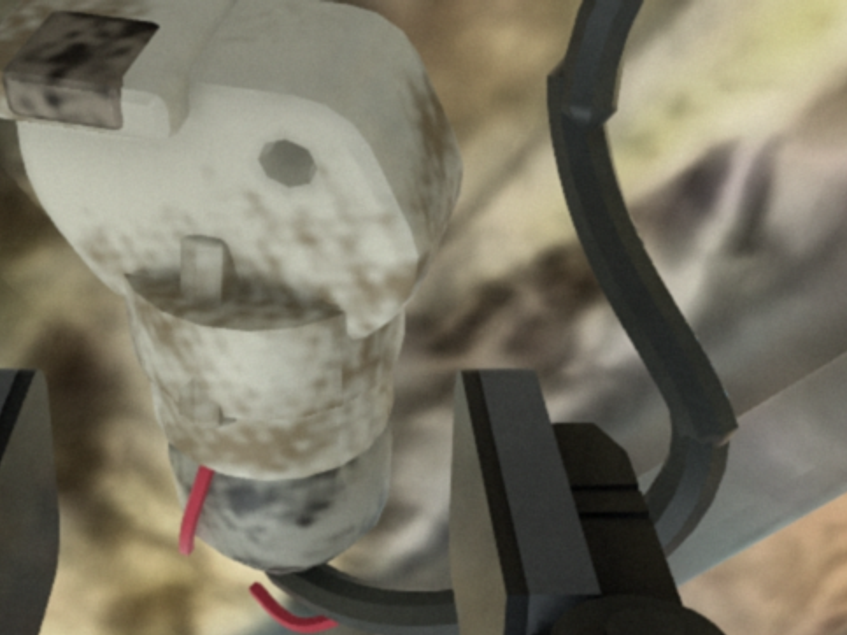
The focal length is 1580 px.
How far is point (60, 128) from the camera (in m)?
0.160
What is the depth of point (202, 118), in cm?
15.3
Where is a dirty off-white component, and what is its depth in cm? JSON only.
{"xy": [323, 146], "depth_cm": 15.1}
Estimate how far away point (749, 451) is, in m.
0.192
